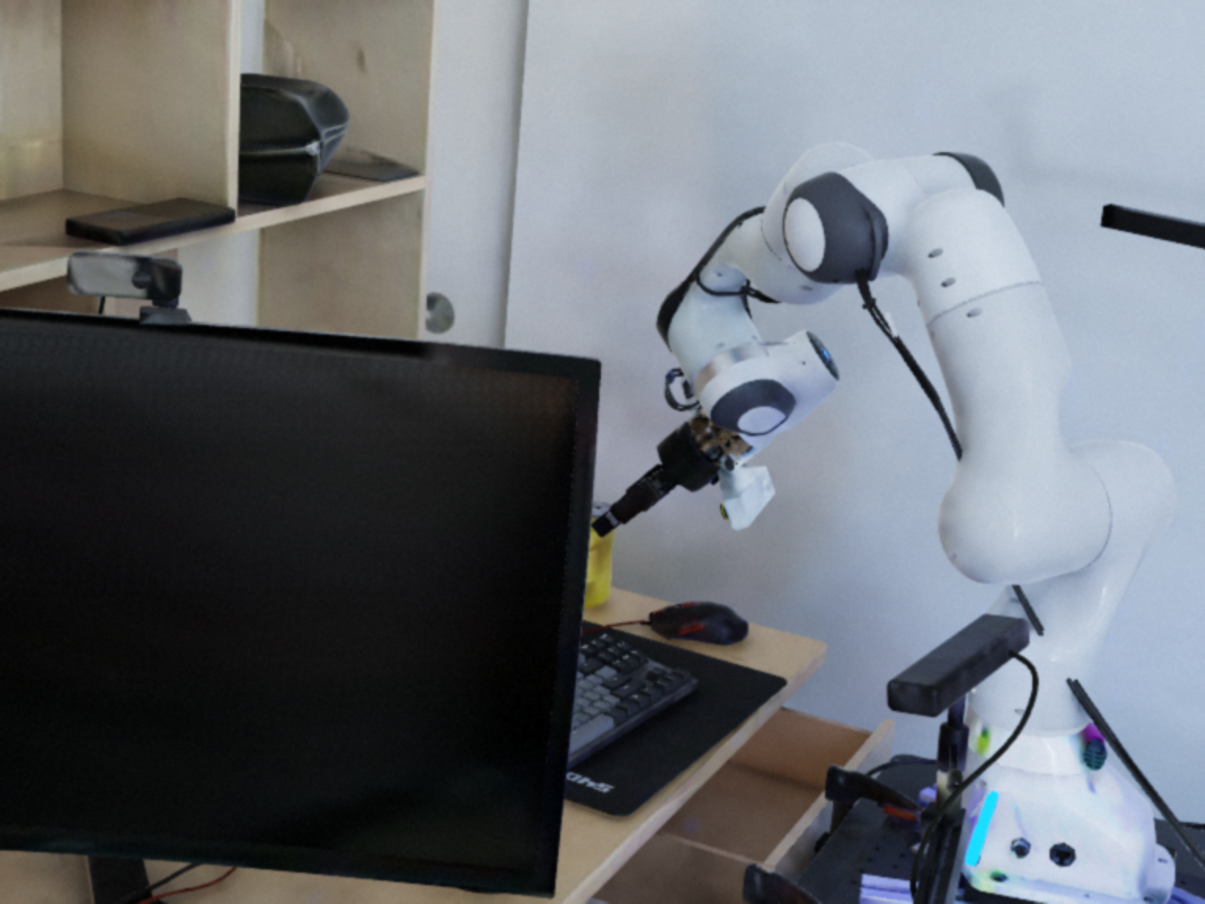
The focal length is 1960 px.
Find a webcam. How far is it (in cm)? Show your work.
Position in the image: (135, 281)
Edges: (65, 281), (181, 292)
Size in the image = sqrt((181 - 65)^2 + (292 - 281)^2) = 117 px
True size ≈ 8.4 cm
Distance = focal length * true size / size in the image = 1960 * 8.4 / 117 = 140.7 cm
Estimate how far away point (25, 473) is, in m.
1.48
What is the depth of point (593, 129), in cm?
271.4
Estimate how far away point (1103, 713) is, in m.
2.59
